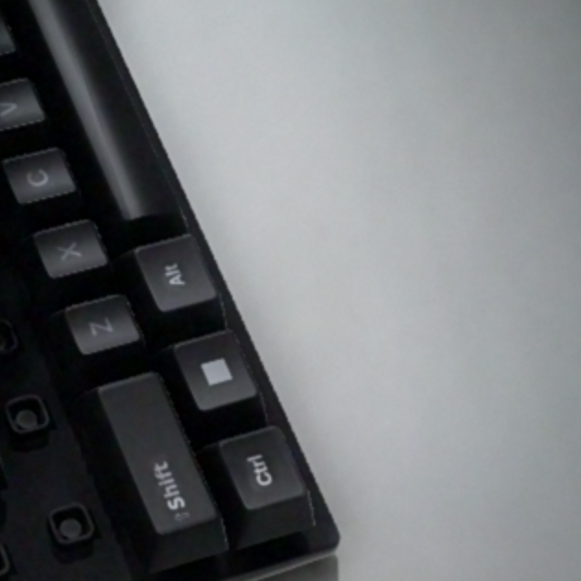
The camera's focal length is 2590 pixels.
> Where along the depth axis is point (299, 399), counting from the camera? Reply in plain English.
Point (299, 399) is at a depth of 55.7 cm.
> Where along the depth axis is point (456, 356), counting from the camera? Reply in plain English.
Point (456, 356) is at a depth of 56.7 cm.
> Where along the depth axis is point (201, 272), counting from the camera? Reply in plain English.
Point (201, 272) is at a depth of 54.4 cm.
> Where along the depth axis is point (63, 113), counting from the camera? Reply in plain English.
Point (63, 113) is at a depth of 56.4 cm.
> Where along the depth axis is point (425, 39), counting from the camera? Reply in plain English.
Point (425, 39) is at a depth of 60.9 cm.
